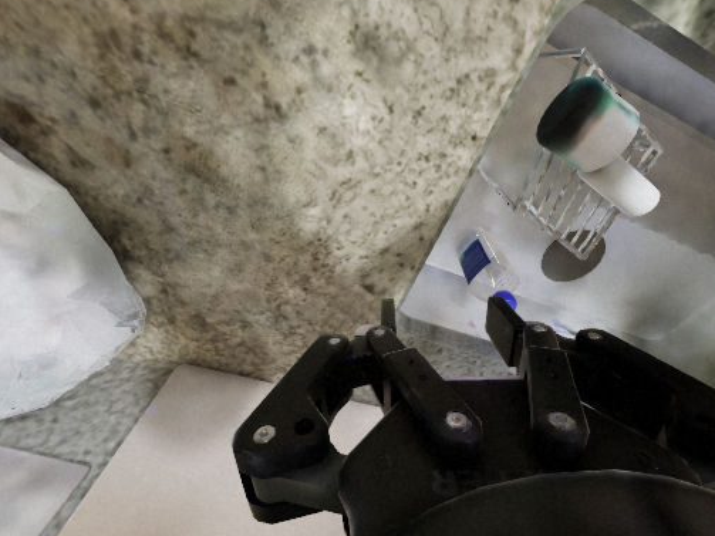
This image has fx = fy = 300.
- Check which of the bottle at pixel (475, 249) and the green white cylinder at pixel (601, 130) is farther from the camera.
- the bottle
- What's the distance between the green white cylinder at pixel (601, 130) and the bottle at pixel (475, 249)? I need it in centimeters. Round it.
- 25 centimeters
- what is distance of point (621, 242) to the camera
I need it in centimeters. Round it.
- 49 centimeters
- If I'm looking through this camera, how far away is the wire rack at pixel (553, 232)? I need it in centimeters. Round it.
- 31 centimeters
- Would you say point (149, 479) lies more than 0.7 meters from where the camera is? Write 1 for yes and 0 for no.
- 0
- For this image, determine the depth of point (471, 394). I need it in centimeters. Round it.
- 8 centimeters
